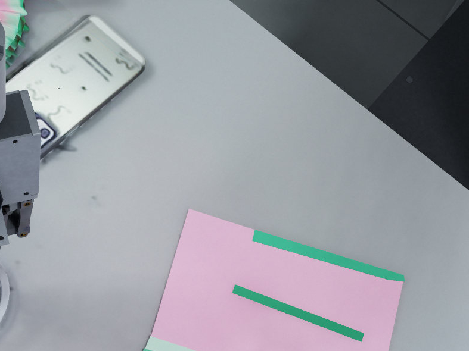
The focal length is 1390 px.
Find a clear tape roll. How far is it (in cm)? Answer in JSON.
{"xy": [2, 278], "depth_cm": 122.6}
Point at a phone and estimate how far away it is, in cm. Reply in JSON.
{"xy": [84, 82], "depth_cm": 131.2}
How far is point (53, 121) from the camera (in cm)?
129.3
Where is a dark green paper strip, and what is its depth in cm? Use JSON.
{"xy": [286, 307], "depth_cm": 125.8}
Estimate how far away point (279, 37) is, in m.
2.234
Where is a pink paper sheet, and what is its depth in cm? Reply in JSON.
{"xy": [316, 279], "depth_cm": 127.5}
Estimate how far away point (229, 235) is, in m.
1.280
